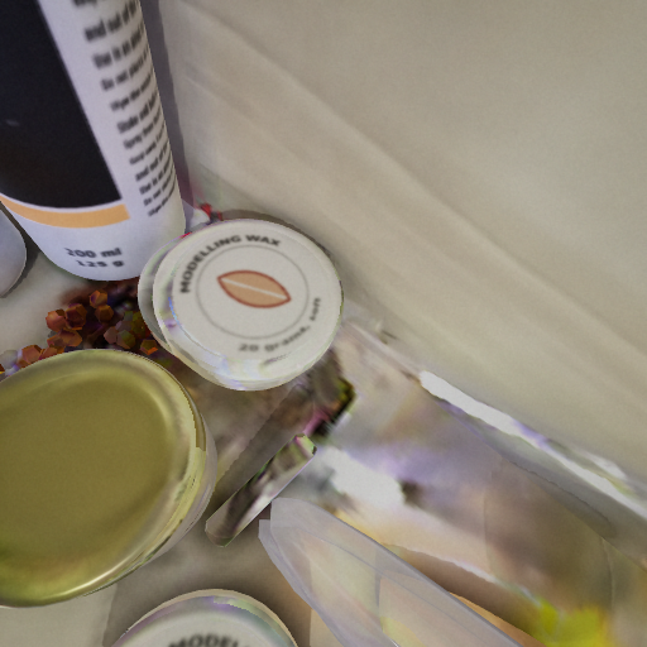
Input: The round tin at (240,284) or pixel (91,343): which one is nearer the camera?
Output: The round tin at (240,284) is in front.
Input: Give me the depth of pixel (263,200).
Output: Close to 0.116 m.
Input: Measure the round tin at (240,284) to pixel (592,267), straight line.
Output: Roughly 0.079 m in a straight line.
